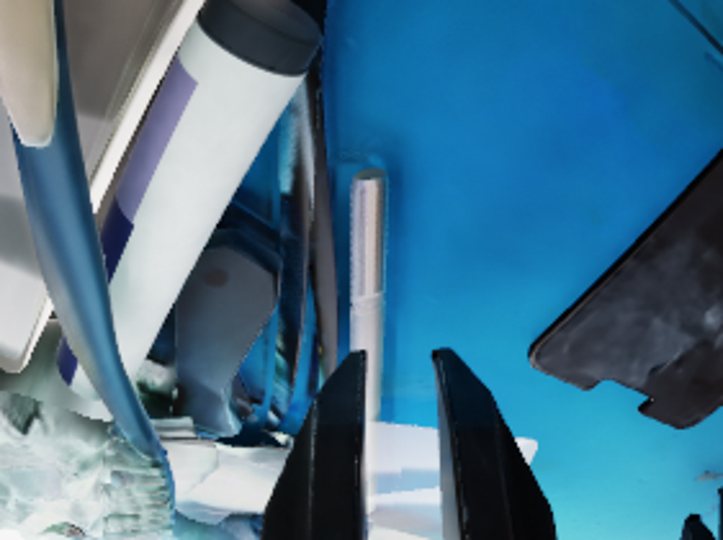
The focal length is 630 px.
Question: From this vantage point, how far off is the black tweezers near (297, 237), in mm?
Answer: 116 millimetres.

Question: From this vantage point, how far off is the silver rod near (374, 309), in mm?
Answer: 127 millimetres.

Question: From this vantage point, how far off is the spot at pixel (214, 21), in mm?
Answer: 77 millimetres.

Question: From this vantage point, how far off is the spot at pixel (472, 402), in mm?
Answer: 102 millimetres.

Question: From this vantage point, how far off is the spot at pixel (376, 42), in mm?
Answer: 97 millimetres.

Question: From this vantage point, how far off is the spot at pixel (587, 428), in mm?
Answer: 164 millimetres.

